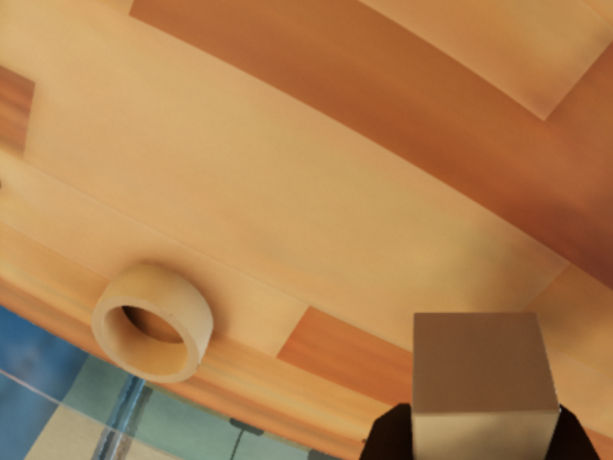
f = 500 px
Camera-to-pale wooden ring at x=162, y=296 range?
(A) 28.0 cm
(B) 15.5 cm
(B)
Would you say the point at x=528, y=185 sits under 16 cm away from the camera?
(A) Yes
(B) No
(A)
Distance from camera to the point at x=54, y=310 minus distance to the point at x=295, y=243: what is it?
(A) 3.9 cm
(B) 2.5 cm
(C) 6.0 cm
(A)
For the log: distance between the pale wooden ring at x=162, y=296 and the point at x=442, y=45?
(A) 5.1 cm
(B) 3.5 cm
(C) 7.5 cm
(D) 10.9 cm
(D)
quick q: the point at x=536, y=61 under 6.7 cm from the cam?
(A) No
(B) Yes
(A)
What's the z-distance of the point at x=335, y=438 from the camera?
(A) 37.7 cm
(B) 20.3 cm
(C) 70.0 cm
(B)
Using depth, how far is the point at x=295, y=243 from the point at x=528, y=185?
(A) 6.9 cm
(B) 14.8 cm
(C) 31.9 cm
(A)
From where this photo was taken, how far away is the point at x=442, y=45?
(A) 21.3 cm
(B) 5.8 cm
(C) 3.0 cm
(D) 11.1 cm
(D)
